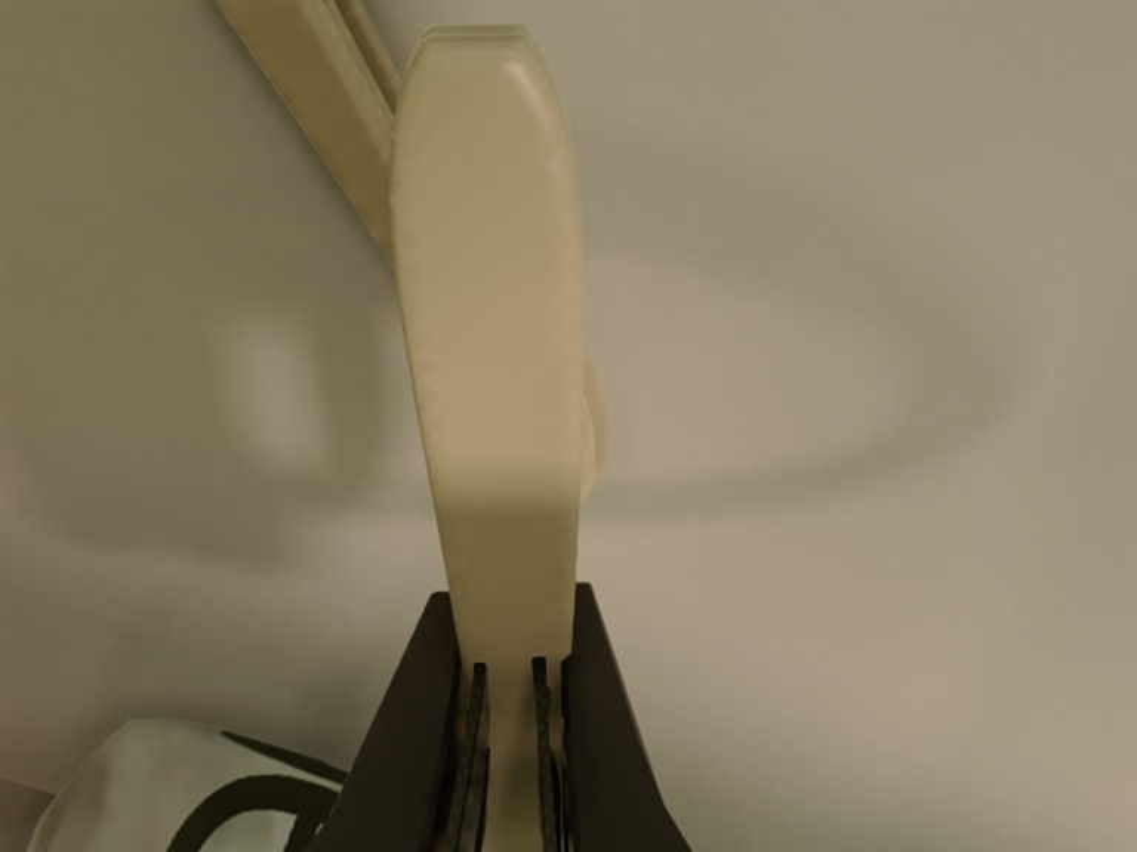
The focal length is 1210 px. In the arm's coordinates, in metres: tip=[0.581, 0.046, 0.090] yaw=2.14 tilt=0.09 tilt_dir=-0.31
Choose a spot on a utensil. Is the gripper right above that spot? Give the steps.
Utensil: at (356, 21)
Going straight down, the gripper lands at: (576, 151)
Gap right in the image ≈ -0.032 m
Gap up in the image ≈ 0.023 m
Image right, in the arm's axes = (cos(yaw), sin(yaw)) = (cos(2.14), sin(2.14)) = (-0.539, 0.842)
Image up, in the arm's axes = (-sin(yaw), cos(yaw)) = (-0.842, -0.539)
Move = gap right × image right + gap up × image up = -0.032 × (-0.539, 0.842) + 0.023 × (-0.842, -0.539) = (-0.002, -0.039) m
New position = tip + move = (0.581, 0.046) + (-0.002, -0.039) = (0.579, 0.007) m
Distance to move = √((-0.002)² + (-0.039)²) = 0.039 m
Lined up (within 0.02 m)? 0.039 ≥ 0.02, so no
